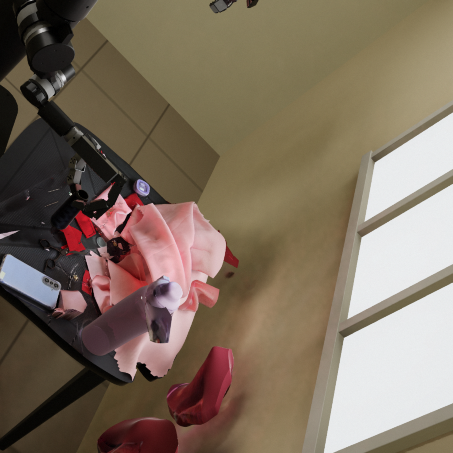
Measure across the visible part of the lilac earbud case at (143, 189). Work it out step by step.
Actual size ~ 5.6 cm
Opposite edges: (133, 184), (149, 192)
Size in pixels = sqrt((149 - 133)**2 + (192 - 184)**2) = 18 px
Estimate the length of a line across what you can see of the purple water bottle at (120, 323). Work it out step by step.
Actual size ~ 9.7 cm
Opposite edges: (111, 307), (130, 340)
Size in pixels = sqrt((130 - 111)**2 + (340 - 307)**2) = 38 px
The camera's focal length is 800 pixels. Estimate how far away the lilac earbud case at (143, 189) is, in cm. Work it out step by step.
Distance = focal length * actual size / size in pixels = 800 * 5.6 / 18 = 248.9 cm
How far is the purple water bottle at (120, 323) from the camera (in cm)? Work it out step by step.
Distance = focal length * actual size / size in pixels = 800 * 9.7 / 38 = 204.2 cm
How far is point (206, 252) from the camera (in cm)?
232.9
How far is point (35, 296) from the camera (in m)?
2.027
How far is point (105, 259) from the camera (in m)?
2.290
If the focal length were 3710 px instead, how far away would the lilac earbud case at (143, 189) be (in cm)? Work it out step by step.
Distance = focal length * actual size / size in pixels = 3710 * 5.6 / 18 = 1154.2 cm
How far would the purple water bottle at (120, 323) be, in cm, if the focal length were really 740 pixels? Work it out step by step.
Distance = focal length * actual size / size in pixels = 740 * 9.7 / 38 = 188.9 cm
